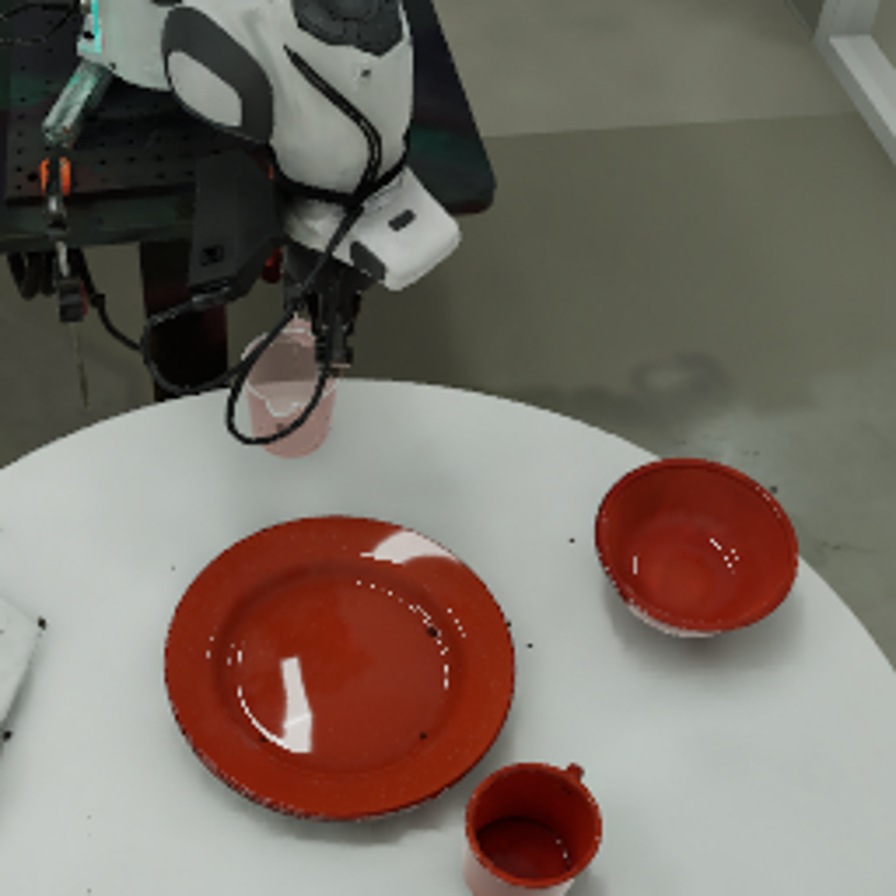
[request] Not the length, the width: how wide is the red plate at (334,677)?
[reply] 10.1 inches
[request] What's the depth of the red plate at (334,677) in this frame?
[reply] 39.5 inches
